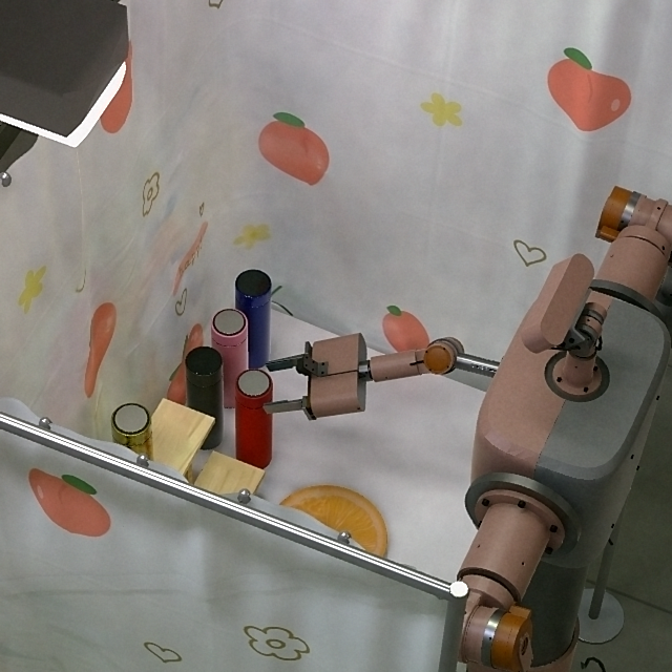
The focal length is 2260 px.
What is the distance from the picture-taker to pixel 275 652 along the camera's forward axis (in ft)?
9.724

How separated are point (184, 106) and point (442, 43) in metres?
0.422

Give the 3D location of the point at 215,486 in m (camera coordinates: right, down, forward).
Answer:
(-0.206, 0.258, 3.856)

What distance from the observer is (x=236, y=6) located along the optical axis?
3599mm

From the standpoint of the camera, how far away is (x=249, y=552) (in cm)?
278.5

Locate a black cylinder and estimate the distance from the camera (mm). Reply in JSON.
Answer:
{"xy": [206, 361], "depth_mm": 3821}

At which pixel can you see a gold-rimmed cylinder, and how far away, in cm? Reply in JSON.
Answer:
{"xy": [127, 422], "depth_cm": 354.1}

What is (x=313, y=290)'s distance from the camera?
13.575 ft

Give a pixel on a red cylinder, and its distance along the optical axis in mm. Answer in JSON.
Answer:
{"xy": [254, 387], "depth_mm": 3796}

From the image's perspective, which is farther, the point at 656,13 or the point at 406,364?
the point at 406,364

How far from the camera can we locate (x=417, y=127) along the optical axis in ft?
12.057

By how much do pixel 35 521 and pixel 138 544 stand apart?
0.163 metres

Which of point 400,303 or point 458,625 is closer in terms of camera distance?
point 458,625

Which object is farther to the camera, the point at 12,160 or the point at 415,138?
the point at 12,160

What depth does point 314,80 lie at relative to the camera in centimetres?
369.3

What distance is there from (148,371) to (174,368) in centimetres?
10.4

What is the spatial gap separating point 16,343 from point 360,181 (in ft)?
2.790

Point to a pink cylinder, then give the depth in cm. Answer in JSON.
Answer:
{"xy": [232, 332], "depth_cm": 386.9}

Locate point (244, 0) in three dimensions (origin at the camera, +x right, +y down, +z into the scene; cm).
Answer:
(-14.7, -53.5, 359.9)

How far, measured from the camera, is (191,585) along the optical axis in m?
2.894

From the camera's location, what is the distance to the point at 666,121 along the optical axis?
343.6 centimetres

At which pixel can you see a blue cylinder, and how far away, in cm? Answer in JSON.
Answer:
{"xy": [247, 282], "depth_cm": 393.4}
